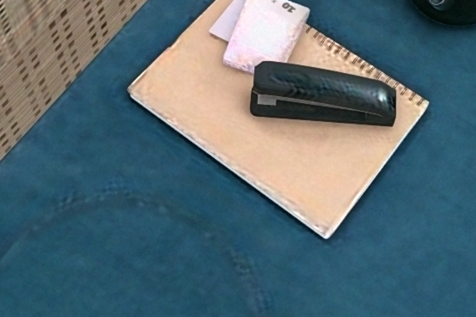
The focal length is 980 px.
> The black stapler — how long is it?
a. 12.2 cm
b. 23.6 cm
a
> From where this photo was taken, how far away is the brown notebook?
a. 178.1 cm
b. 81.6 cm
b
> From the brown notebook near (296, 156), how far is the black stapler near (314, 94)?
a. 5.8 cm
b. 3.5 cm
a
